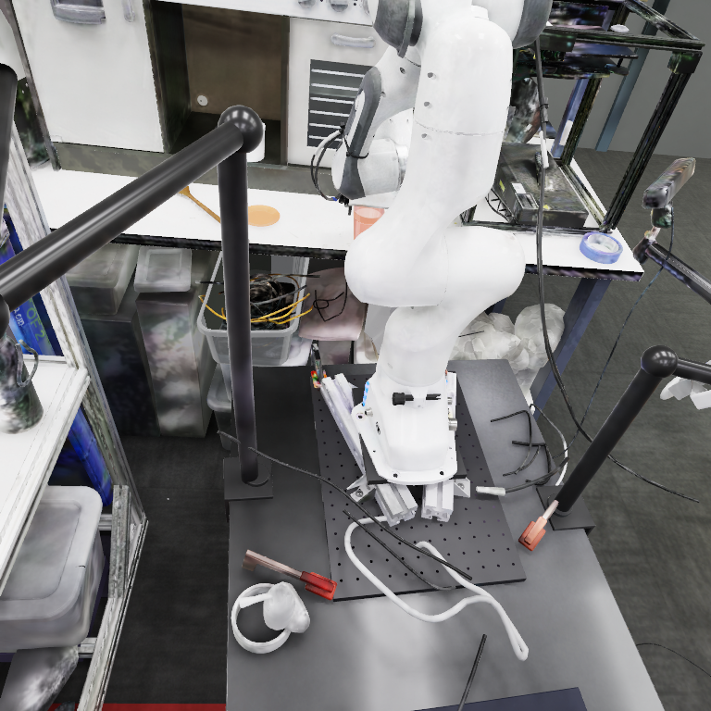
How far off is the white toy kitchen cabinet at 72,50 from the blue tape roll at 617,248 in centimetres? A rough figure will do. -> ~137 cm
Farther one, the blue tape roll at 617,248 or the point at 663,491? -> The point at 663,491
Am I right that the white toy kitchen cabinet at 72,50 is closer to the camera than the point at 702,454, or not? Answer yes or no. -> Yes
